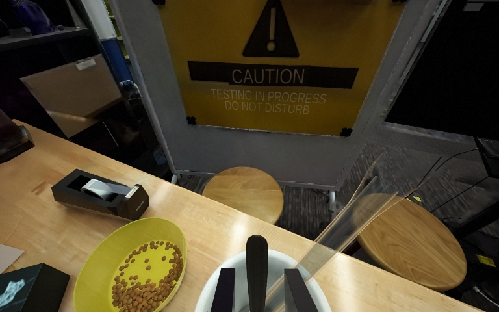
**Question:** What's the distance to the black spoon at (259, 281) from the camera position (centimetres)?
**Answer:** Maybe 12.7 cm.

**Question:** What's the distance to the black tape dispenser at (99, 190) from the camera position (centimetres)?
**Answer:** Maybe 28.9 cm.

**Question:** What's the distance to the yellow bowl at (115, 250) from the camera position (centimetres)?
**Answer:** Maybe 25.0 cm.

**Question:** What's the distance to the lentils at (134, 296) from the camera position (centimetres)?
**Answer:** Maybe 22.5 cm.

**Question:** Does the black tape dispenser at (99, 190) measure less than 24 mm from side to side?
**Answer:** No

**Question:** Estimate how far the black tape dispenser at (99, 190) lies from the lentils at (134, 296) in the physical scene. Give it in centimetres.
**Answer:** About 16.5 cm.

